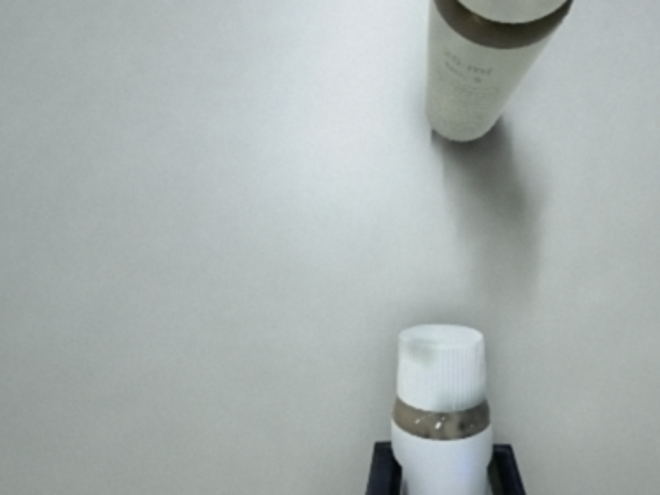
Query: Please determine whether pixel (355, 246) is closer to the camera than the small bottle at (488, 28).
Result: No.
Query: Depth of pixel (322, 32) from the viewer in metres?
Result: About 0.117 meters.
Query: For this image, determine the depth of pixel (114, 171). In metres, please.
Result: About 0.134 meters.
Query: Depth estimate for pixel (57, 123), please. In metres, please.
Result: About 0.139 meters.
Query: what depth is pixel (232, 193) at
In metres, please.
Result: About 0.125 meters.
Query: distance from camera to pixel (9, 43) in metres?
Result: About 0.143 meters.
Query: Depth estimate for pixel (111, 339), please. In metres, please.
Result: About 0.135 meters.
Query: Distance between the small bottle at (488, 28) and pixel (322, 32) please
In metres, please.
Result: About 0.084 meters.
